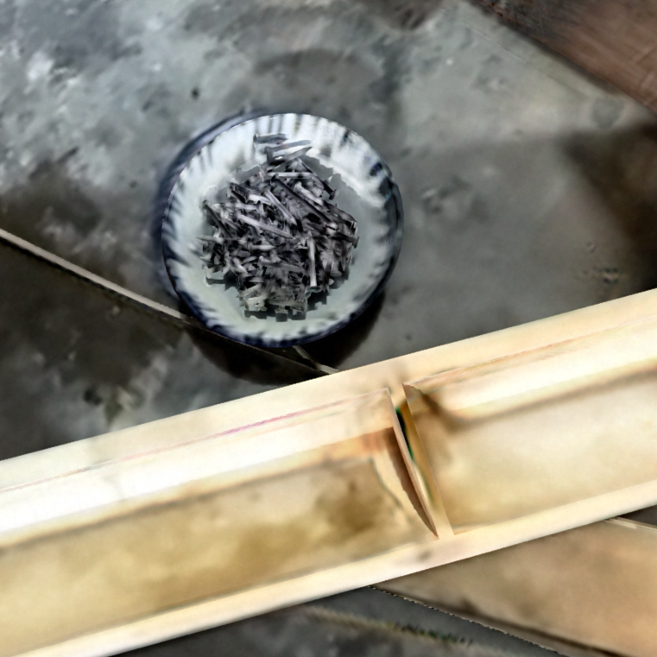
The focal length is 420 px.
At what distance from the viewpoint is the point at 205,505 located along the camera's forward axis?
13.3 centimetres

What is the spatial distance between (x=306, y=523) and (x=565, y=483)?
0.253 ft

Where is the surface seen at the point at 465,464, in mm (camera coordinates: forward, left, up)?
(133, -43, -43)

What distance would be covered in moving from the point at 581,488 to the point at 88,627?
0.464ft

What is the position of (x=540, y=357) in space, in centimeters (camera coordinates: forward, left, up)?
(13.0, -6.5, -0.9)

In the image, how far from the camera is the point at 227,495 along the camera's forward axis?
13.3cm

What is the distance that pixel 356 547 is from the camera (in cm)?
11.8

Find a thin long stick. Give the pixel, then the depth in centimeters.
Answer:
[19,240], 18.8 centimeters

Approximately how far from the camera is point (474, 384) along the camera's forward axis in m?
0.132

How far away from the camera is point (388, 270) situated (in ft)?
0.467

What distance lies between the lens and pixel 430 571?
14.4cm

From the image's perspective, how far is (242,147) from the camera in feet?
0.539

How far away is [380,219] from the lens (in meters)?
0.158

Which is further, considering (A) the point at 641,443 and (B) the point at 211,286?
(B) the point at 211,286

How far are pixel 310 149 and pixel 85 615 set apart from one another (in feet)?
0.556

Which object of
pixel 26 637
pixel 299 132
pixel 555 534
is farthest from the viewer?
pixel 299 132

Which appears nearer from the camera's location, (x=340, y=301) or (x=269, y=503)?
(x=269, y=503)

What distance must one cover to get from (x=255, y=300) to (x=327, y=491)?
7.1 centimetres
